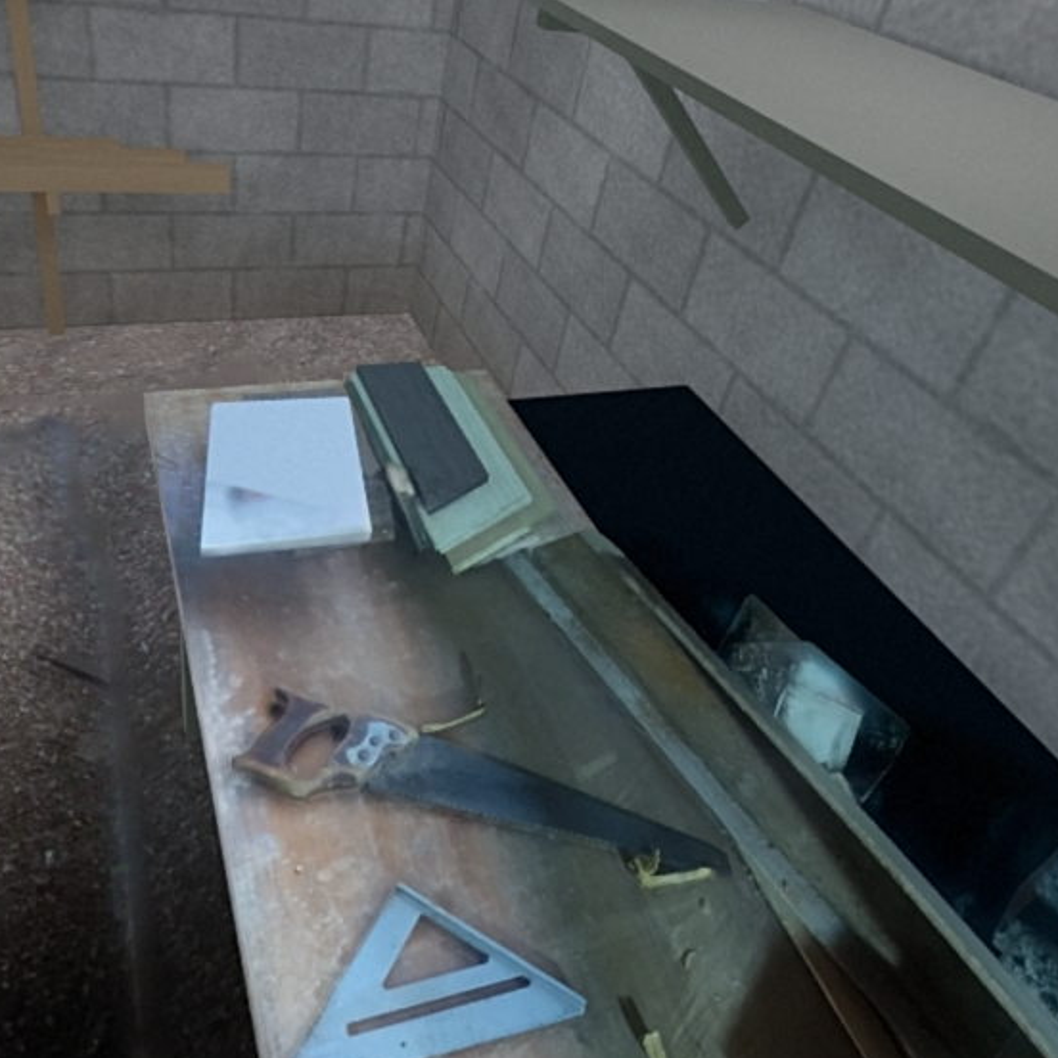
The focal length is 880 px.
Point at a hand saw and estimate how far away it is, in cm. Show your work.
Location: (399, 746)
Opposite edges: (258, 736), (728, 860)
Size in the image = √((728 - 258)² + (860 - 736)²) = 486 px
Real size ≈ 47.4 cm
Distance from the camera = focal length · real size / size in the image = 880 · 47.4 / 486 = 85.8 cm
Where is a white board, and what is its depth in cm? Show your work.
Location: (265, 449)
Opposite edges: (205, 480), (362, 471)
Size in the image = √((362 - 205)² + (480 - 471)²) = 157 px
Real size ≈ 19.2 cm
Distance from the camera = focal length · real size / size in the image = 880 · 19.2 / 157 = 107.6 cm
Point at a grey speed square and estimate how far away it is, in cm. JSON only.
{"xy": [355, 1003], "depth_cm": 70.5}
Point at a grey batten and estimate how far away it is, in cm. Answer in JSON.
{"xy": [719, 809], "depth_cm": 88.4}
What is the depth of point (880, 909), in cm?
79.5
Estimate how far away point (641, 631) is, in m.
1.030
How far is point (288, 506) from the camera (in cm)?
103.4
